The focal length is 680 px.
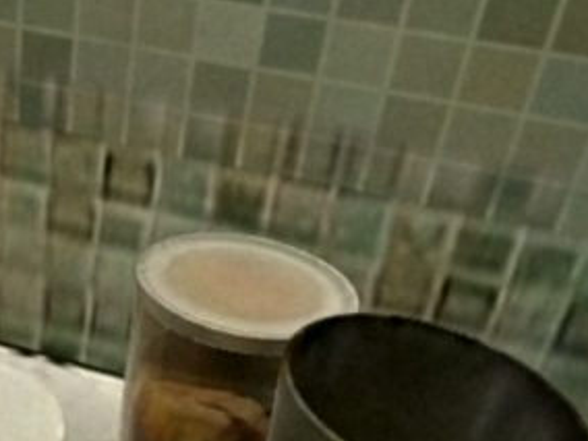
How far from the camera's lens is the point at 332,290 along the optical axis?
324 millimetres

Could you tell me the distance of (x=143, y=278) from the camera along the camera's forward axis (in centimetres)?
29.2

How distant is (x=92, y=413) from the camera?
406 mm

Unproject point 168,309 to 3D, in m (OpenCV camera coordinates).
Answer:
(-0.051, 0.037, 0.272)

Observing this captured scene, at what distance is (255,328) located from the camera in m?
0.275

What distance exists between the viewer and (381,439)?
0.270 metres

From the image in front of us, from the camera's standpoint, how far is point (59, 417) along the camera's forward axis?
0.307m

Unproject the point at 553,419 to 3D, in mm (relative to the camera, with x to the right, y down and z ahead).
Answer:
(80, 63, 227)

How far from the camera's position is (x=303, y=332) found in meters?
0.230

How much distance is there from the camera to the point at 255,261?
0.337m

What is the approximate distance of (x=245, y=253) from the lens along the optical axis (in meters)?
0.344
